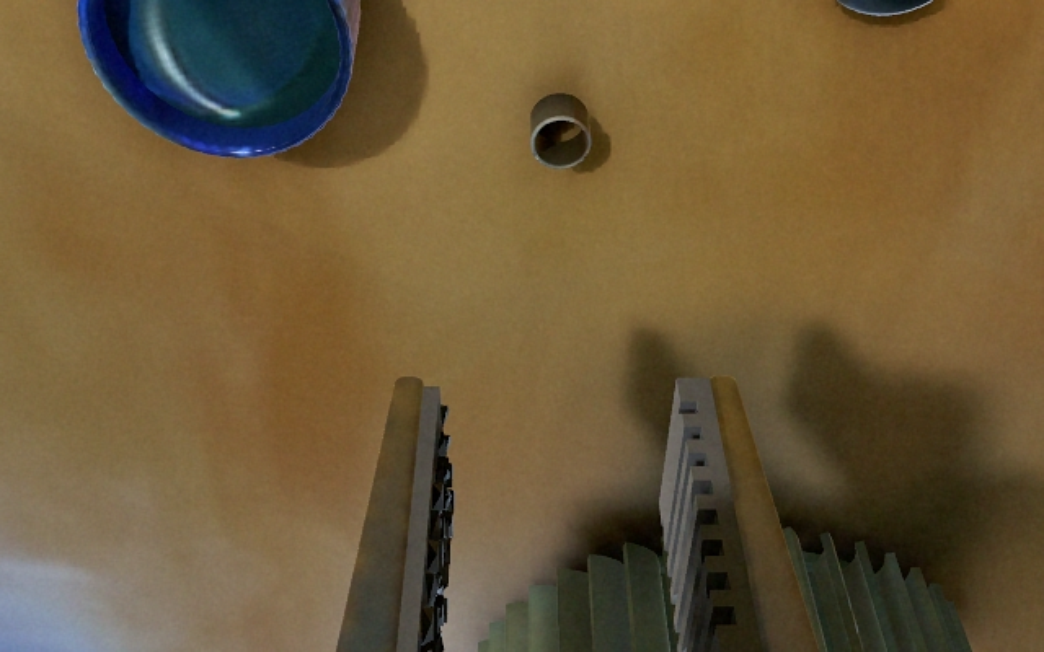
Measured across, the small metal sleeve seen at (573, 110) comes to 1 centimeter.
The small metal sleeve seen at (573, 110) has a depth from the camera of 18 centimeters.
